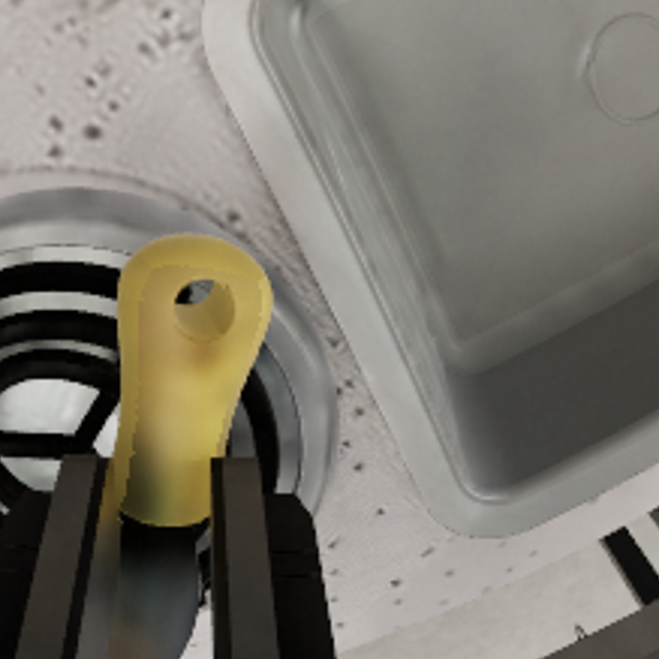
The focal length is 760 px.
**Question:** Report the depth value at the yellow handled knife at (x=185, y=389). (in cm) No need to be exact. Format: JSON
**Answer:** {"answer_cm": 10}

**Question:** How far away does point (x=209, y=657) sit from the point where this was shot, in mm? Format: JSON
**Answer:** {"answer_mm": 238}

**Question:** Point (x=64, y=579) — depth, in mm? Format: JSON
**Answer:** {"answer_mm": 82}

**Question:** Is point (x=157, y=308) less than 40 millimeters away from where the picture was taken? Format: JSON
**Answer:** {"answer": false}

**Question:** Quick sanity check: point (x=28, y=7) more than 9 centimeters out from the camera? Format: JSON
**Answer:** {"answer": true}

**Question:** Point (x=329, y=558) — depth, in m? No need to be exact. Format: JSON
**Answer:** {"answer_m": 0.22}

